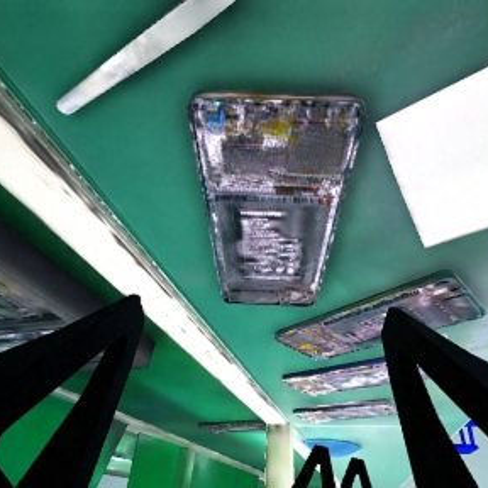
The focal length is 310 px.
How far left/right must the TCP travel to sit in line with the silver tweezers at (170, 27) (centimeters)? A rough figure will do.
Left 3 cm.
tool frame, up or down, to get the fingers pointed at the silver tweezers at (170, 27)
Up.
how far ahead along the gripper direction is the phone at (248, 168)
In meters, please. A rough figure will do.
0.06 m.
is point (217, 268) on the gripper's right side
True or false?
False.
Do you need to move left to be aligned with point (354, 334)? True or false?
False.
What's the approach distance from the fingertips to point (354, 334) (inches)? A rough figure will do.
5 in.
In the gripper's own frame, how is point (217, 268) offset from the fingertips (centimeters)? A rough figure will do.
Left 3 cm / down 4 cm / forward 9 cm.
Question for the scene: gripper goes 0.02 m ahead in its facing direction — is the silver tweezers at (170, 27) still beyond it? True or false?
True.
